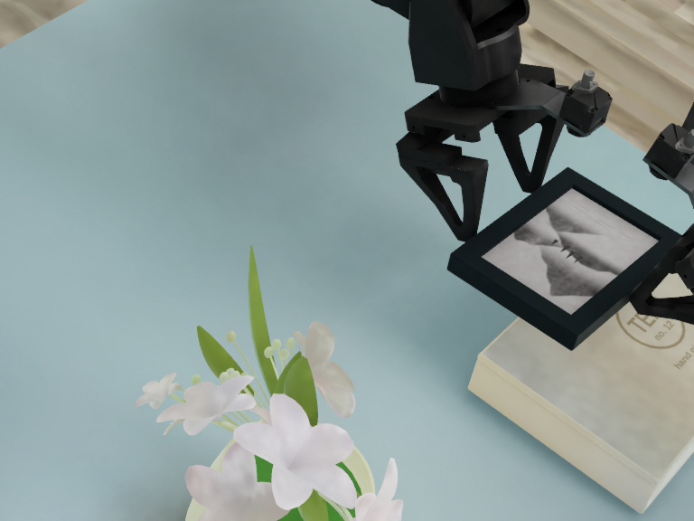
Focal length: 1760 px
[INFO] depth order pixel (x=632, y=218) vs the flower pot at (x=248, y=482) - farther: pixel (x=632, y=218)
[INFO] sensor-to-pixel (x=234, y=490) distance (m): 1.01
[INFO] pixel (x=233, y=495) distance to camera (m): 1.01
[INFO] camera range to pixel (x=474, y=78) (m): 1.21
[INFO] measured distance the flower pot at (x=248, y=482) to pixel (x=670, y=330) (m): 0.44
